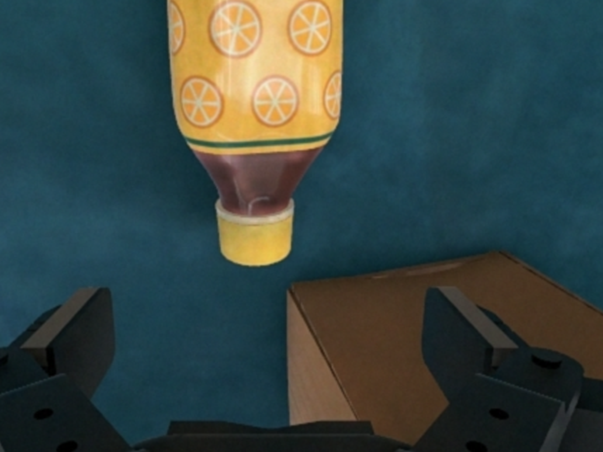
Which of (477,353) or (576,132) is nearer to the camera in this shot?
(477,353)

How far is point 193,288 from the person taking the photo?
24.3 cm

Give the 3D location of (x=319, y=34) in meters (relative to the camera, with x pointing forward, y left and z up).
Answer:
(0.156, -0.005, 0.059)

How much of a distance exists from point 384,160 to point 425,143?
2.2 centimetres

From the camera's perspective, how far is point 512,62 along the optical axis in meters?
0.243

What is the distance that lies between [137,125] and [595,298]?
0.292 meters

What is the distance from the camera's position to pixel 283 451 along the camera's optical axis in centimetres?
6.9

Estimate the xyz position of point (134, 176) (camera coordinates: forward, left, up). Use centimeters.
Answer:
(21.3, 7.3, 2.2)

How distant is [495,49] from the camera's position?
238mm

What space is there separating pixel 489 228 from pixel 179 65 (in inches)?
7.63

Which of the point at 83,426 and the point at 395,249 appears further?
the point at 395,249

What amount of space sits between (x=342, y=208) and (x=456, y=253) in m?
0.075

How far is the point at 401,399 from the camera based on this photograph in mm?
176

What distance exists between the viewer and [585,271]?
31.2cm

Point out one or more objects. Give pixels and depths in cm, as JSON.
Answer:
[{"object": "yellow tea bottle", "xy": [232, 40], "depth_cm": 14.8}]

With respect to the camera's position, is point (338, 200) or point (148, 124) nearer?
point (148, 124)

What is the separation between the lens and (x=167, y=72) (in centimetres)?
20.1

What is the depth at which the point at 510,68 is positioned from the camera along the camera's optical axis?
244mm
